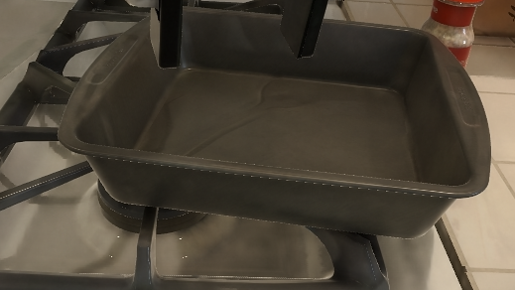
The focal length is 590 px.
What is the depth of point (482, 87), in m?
0.545
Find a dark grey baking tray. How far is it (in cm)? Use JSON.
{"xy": [391, 170], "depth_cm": 37.1}
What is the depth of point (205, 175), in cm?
29.8
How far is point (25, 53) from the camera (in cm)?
55.7
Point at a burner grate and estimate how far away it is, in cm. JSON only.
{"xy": [355, 256], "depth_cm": 31.7}
